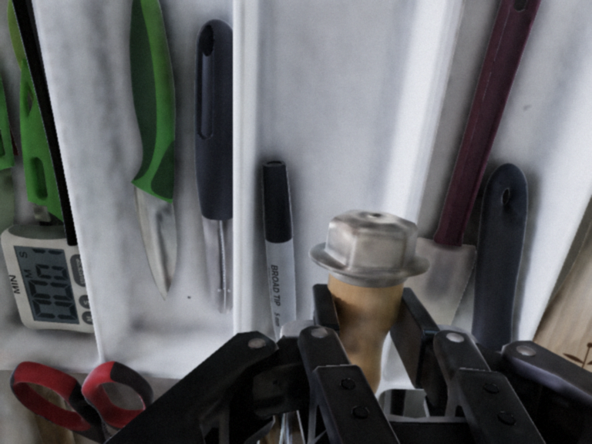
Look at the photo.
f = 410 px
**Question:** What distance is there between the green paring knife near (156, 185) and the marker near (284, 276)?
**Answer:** Around 10.2 centimeters, point to point.

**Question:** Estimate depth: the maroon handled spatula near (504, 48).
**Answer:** About 22.2 centimeters from the camera.

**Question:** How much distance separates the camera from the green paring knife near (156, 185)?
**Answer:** Around 25.5 centimeters.

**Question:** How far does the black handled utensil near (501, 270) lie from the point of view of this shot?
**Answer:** I'd estimate 25.9 centimeters.

